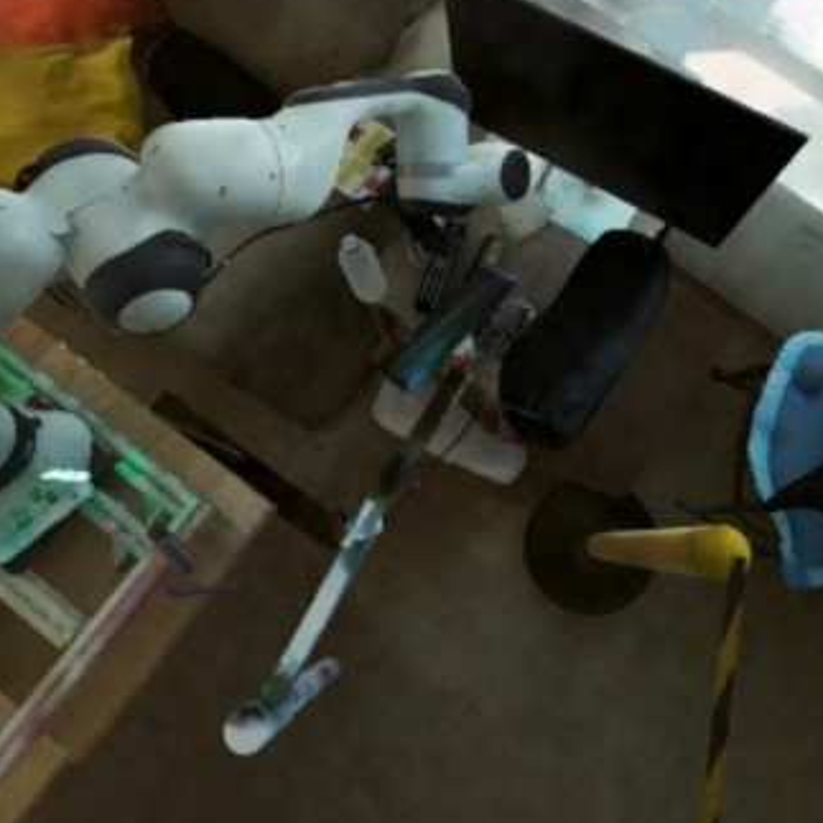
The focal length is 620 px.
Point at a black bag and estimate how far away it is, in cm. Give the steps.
Location: (633, 273)
Endpoints: (517, 433), (648, 236)
Apparent size = sqrt((648 - 517)**2 + (433 - 236)**2) = 237 px
Real size ~ 41.1 cm
Distance = focal length * real size / apparent size = 620 * 41.1 / 237 = 107.5 cm
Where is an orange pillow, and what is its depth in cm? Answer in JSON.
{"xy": [70, 3], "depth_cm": 145.0}
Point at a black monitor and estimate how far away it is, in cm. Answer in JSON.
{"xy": [679, 166], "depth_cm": 99.9}
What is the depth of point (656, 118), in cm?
92.9
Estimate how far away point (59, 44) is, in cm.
141.4
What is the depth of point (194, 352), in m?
1.083
